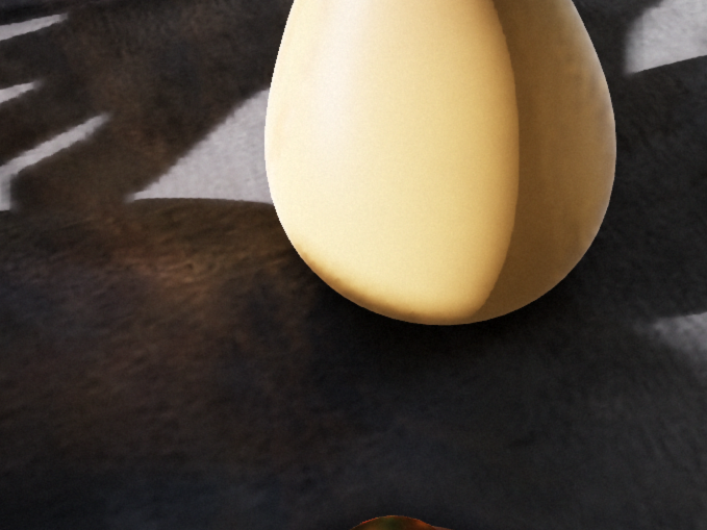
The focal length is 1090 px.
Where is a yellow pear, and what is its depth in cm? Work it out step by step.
Pixel: (465, 18)
Edges: (275, 65), (600, 65)
Size in the image = 600 - 275 = 325 px
Actual size ~ 6.5 cm
Distance = focal length * actual size / size in the image = 1090 * 6.5 / 325 = 21.8 cm
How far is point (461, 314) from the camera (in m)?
0.22
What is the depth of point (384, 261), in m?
0.21
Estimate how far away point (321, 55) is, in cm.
20.9
